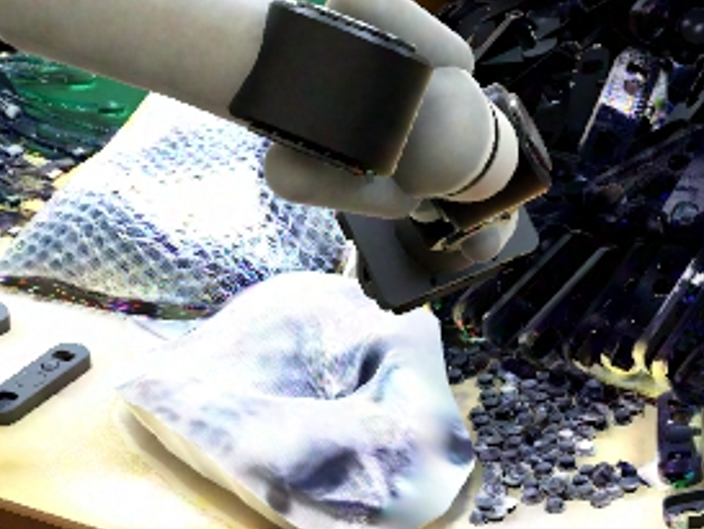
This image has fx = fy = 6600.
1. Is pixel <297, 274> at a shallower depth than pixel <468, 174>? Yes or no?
No.
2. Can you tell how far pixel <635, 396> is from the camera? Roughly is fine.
Roughly 4.0m.
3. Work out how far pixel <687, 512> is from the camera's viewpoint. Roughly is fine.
Roughly 3.9m.
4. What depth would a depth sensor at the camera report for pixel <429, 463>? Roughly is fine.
Roughly 3.9m.
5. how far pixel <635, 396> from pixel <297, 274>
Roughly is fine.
Roughly 0.2m.
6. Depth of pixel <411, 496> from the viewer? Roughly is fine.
Roughly 3.9m.
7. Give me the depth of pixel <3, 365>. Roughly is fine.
Roughly 4.1m.
